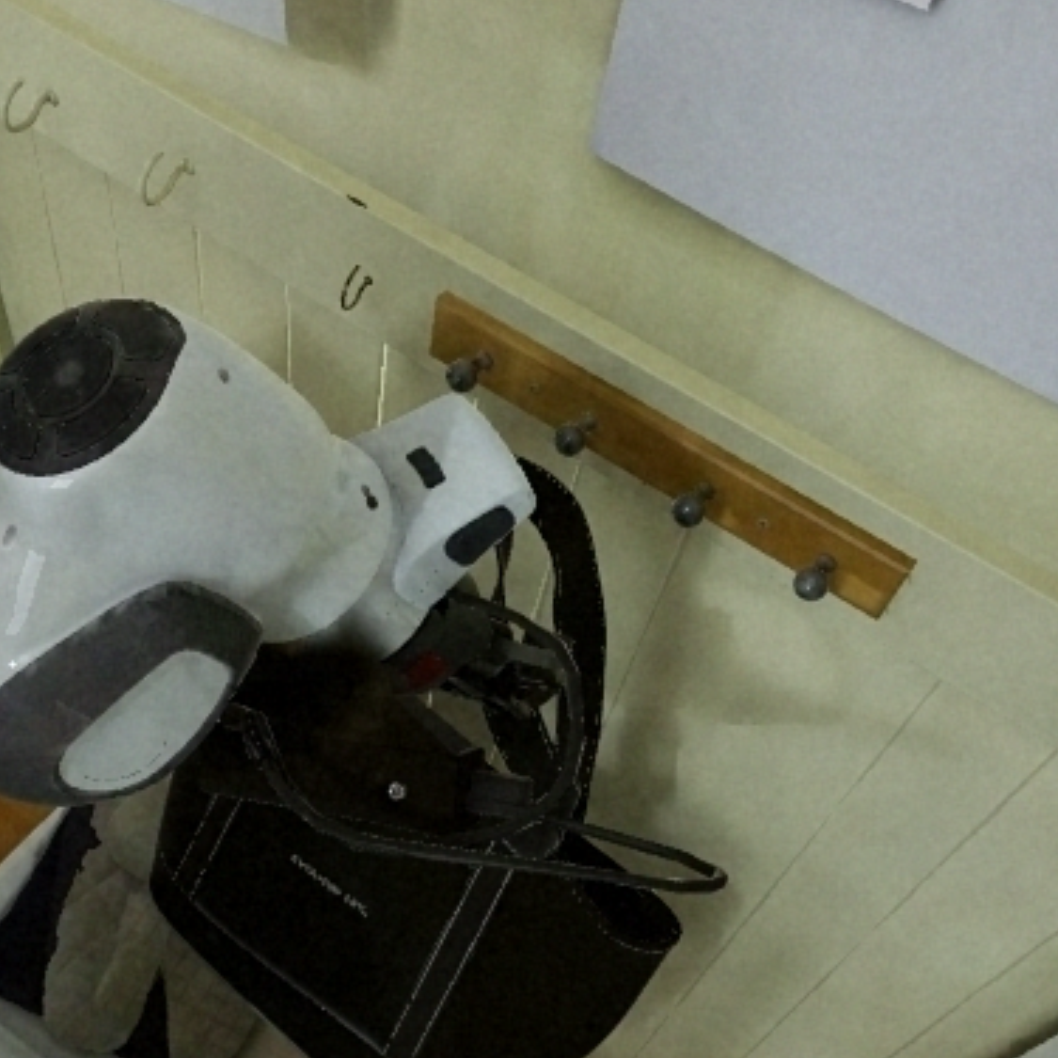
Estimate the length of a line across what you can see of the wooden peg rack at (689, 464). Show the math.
Actual size ≈ 31.4 cm
Edges: (434, 320), (896, 590)
Size in pixels = √((896 - 434)² + (590 - 320)²) = 535 px
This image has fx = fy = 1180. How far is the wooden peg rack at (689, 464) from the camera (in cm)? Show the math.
Distance from the camera = focal length · actual size / size in pixels = 1180 · 31.4 / 535 = 69.3 cm
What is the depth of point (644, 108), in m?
0.564
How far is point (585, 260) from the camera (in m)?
0.660
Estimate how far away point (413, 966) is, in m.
0.947
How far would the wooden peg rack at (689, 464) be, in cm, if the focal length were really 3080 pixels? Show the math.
Distance from the camera = focal length · actual size / size in pixels = 3080 · 31.4 / 535 = 180.8 cm
